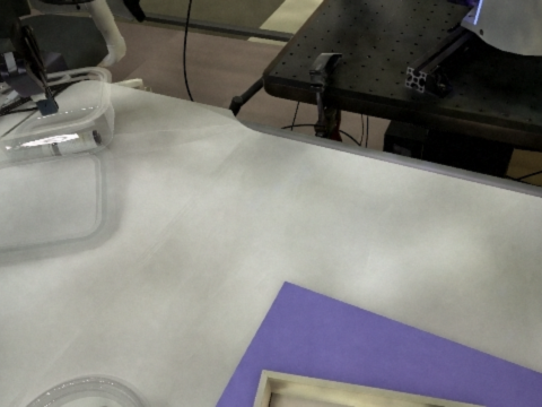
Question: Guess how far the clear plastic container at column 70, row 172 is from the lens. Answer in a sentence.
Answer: In this image, the depth of the clear plastic container at column 70, row 172 is roughly 61.1 centimetres.

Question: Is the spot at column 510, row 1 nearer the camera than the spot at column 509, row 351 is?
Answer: nope

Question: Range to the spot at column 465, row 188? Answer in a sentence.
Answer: In camera coordinates, the spot at column 465, row 188 has a depth of 57.2 centimetres.

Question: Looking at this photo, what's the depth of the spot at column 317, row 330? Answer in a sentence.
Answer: The picture puts the spot at column 317, row 330 at a depth of 46.1 centimetres.

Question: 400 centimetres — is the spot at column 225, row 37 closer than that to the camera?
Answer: yep

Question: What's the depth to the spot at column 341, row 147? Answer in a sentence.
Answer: Relative to the camera, the spot at column 341, row 147 sits at a depth of 65.0 centimetres.

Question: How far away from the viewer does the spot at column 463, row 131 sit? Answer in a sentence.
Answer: The spot at column 463, row 131 has a depth from the camera of 64.3 centimetres.

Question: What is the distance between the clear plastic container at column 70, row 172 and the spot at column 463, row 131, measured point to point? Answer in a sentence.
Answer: The real-world distance between the clear plastic container at column 70, row 172 and the spot at column 463, row 131 is approximately 52.4 centimetres.

